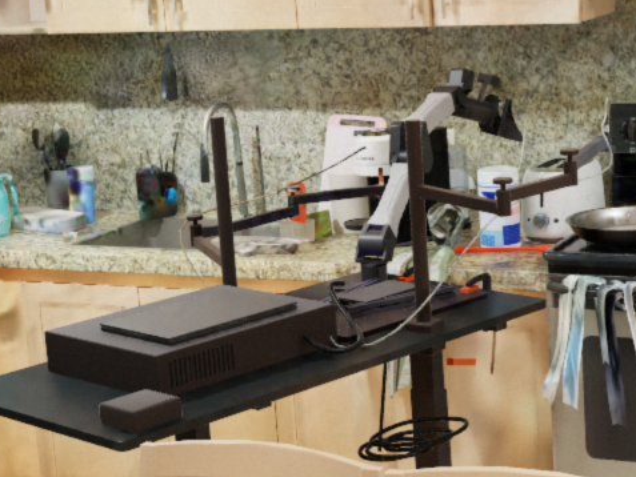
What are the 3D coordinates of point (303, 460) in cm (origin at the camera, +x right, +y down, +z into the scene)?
(-2.4, 37.2, 291.8)

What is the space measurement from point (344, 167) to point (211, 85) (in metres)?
0.585

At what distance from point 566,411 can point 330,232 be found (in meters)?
0.927

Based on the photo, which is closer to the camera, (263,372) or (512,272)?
(263,372)

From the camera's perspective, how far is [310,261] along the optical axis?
14.989 feet

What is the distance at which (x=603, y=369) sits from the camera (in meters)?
4.190

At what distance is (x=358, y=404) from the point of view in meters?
4.617

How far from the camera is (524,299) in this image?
12.939 feet

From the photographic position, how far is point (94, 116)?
549.3 cm

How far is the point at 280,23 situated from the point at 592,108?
2.927 feet

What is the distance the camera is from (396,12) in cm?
461.7

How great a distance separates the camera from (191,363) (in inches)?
134.13

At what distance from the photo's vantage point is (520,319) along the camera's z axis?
434.7 centimetres

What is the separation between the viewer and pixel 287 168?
5.218 metres

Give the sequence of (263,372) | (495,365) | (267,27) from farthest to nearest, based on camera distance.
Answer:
(267,27) → (495,365) → (263,372)

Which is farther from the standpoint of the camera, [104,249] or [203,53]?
[203,53]

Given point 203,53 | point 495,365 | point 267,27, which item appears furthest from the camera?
point 203,53

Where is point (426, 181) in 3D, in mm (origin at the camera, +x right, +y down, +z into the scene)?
(294, -154, 4722)

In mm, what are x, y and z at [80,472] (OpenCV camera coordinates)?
(-689, 680, 5081)

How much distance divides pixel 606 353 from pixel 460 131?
107.7 cm

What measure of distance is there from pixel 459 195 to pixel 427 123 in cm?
72.1

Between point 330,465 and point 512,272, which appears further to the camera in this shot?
point 512,272

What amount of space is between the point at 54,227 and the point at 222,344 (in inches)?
72.77
